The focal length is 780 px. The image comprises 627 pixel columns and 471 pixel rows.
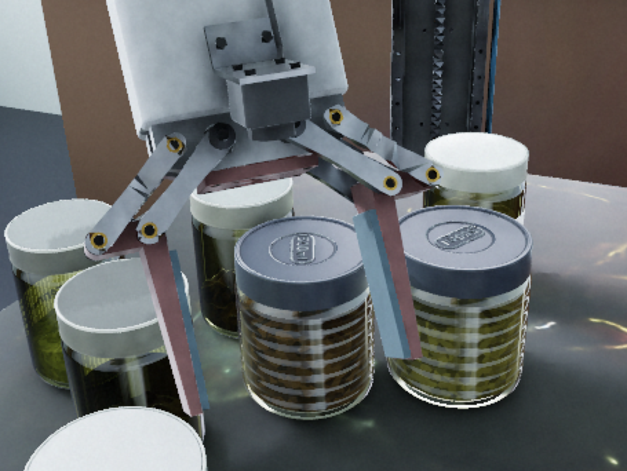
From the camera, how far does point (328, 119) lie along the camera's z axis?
306 millimetres

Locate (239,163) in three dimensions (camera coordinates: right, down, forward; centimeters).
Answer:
(-2.8, -2.8, 29.8)

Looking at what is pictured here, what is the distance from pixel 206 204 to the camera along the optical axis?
0.54m

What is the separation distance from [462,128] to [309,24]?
1006mm

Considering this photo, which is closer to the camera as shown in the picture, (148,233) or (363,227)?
(148,233)

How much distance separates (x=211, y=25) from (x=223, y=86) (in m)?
0.02

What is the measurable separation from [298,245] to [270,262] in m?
0.03

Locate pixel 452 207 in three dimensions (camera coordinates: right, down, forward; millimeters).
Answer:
(95, -20, 547)

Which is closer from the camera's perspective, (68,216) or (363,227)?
(363,227)

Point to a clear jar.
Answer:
(459, 338)

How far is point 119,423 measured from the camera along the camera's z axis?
347 mm

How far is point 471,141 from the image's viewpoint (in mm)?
628

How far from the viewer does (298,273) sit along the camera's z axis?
0.48 m

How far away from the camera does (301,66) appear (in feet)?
0.88

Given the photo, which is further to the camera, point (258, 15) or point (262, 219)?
point (262, 219)

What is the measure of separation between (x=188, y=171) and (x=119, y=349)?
0.16 m

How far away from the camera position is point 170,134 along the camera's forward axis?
0.941 ft

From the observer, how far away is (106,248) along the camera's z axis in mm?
275
